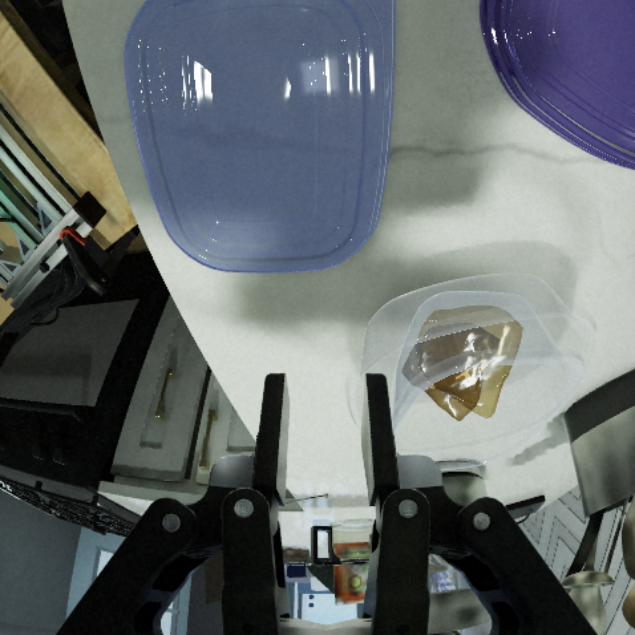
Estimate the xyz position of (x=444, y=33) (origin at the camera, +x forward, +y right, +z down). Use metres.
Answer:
(0.115, 0.052, -0.117)

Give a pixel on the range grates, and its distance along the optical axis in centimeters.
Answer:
(75, 508), 82.0 centimeters

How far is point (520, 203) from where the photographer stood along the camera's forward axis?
0.572 ft

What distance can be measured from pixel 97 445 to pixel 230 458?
0.891 m

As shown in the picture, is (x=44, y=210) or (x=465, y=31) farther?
(x=44, y=210)

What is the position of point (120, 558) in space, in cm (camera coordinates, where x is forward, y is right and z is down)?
(6.9, -4.9, 6.0)

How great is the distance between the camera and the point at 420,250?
0.201 meters

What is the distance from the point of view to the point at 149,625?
0.071 m

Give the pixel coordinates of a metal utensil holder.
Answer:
(617, 462)

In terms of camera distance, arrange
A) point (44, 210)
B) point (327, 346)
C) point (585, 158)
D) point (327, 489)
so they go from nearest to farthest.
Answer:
point (585, 158) → point (327, 346) → point (44, 210) → point (327, 489)

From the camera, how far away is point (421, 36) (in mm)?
117

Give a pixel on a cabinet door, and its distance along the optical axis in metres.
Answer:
(183, 369), 0.964 metres

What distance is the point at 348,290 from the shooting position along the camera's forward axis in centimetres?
22.5

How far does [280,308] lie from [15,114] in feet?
1.317

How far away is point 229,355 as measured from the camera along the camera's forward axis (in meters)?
0.276

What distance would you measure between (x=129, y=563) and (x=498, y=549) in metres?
0.089

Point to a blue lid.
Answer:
[274,128]

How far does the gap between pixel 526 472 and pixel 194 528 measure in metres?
0.629

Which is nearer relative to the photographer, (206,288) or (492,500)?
(492,500)

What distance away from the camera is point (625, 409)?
28.3 cm

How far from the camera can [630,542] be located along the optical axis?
22.6 cm
